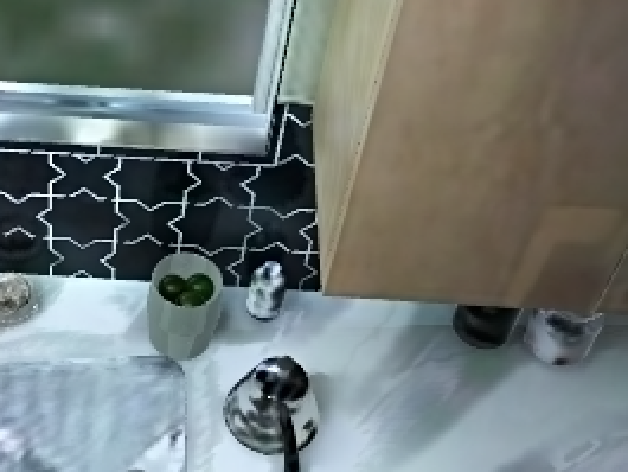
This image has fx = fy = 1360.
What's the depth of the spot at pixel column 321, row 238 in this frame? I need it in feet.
Roughly 6.2 ft
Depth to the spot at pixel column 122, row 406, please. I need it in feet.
Roughly 7.1 ft
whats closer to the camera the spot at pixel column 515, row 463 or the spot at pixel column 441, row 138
The spot at pixel column 441, row 138
